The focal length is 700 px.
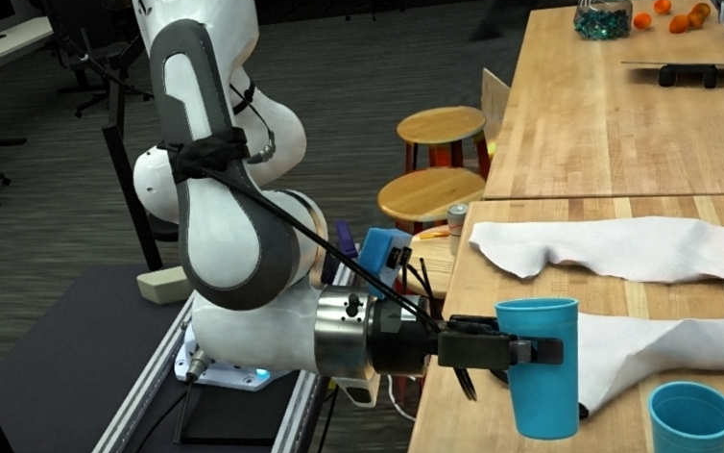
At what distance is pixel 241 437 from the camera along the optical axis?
0.954 metres

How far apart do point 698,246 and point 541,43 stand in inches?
52.52

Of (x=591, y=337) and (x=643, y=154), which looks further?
(x=643, y=154)

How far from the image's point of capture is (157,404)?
105.7 cm

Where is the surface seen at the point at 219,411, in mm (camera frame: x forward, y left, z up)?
(1007, 206, -266)

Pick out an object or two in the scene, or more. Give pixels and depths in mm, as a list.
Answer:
- light blue cup [535,394]: 616 mm
- stool [438,135]: 2516 mm
- white cloth [612,359]: 871 mm

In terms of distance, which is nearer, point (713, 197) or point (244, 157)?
point (244, 157)

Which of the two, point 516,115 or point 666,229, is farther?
point 516,115

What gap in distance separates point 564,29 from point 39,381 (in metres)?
1.949

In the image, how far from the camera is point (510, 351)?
593mm

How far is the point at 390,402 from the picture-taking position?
7.732 feet

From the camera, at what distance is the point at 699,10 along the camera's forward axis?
217.0cm

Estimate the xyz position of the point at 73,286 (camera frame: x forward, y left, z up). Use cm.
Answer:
(141.0, 59.1, -12.2)

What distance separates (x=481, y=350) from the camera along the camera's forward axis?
586 millimetres

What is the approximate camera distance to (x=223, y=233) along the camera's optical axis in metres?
0.560

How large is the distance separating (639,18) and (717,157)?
97.2 cm

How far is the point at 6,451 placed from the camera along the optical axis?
963 millimetres

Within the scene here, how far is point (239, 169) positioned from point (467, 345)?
0.786 feet
